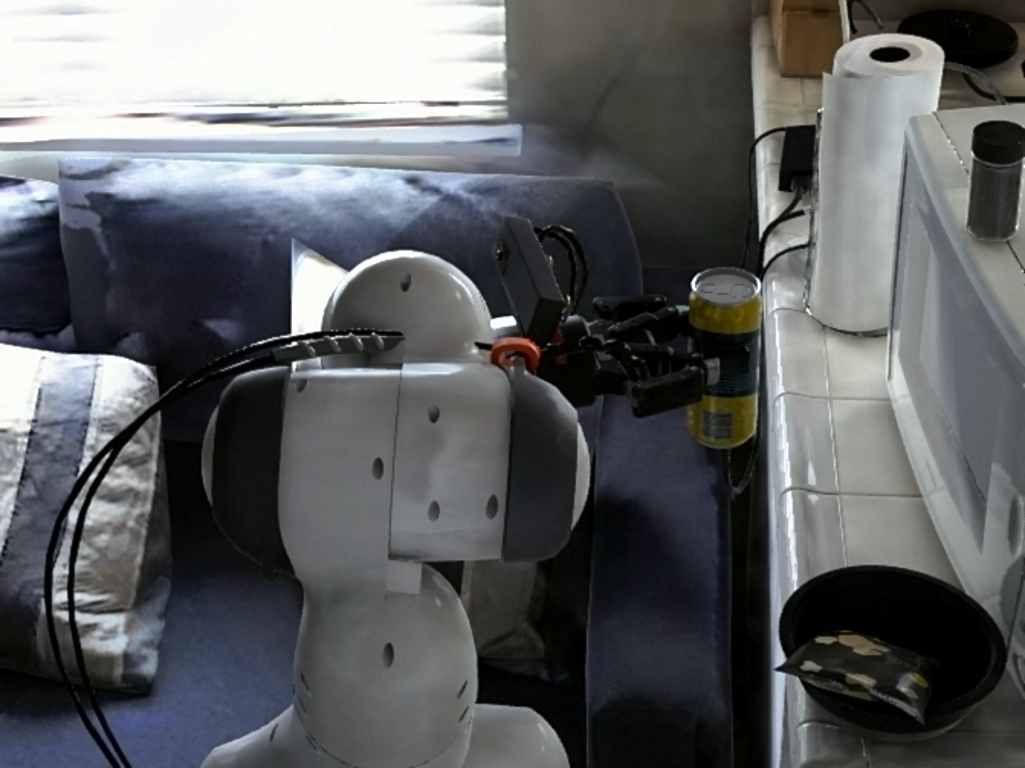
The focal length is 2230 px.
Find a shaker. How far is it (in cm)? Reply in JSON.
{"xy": [989, 223], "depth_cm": 181.4}
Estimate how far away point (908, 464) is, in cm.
208.3
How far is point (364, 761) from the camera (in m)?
1.295
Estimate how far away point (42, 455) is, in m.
2.642
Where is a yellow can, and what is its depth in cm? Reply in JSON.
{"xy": [721, 324], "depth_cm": 174.4}
